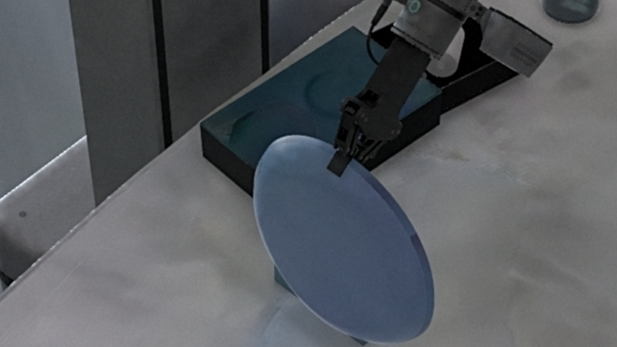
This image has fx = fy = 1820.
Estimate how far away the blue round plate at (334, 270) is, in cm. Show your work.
True size ~ 24.4 cm
Edges: (271, 144), (411, 340)
Apparent size = sqrt((411 - 271)**2 + (340 - 144)**2) = 241 px
Depth = focal length * true size / apparent size = 1820 * 24.4 / 241 = 184.3 cm
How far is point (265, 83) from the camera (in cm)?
214.2
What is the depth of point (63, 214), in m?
2.728
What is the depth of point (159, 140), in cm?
240.6
